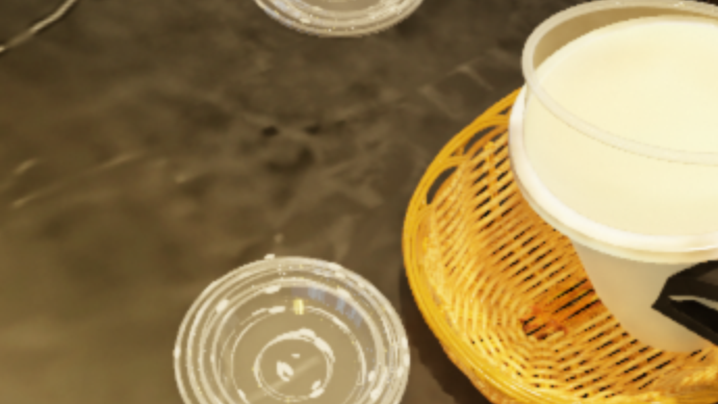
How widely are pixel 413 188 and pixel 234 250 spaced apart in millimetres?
84

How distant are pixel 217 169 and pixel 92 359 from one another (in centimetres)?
10.6

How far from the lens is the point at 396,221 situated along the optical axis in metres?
0.574

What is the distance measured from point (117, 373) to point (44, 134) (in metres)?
0.126

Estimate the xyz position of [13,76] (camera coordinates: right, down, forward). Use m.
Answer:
(-0.157, -0.057, 0.611)

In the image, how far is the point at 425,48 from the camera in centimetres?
63.3

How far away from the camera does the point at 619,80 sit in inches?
17.10

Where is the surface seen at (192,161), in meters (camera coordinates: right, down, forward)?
(-0.073, -0.018, 0.588)

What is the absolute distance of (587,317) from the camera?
1.784 feet

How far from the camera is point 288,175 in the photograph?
586 mm

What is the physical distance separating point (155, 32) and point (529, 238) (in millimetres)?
204

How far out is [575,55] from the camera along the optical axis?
17.54 inches

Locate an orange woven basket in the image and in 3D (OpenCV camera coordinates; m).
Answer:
(436, 298), at (0.029, 0.037, 0.507)

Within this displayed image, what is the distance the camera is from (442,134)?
0.603 metres

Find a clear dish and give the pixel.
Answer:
(321, 388)

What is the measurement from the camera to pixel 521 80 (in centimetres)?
62.5
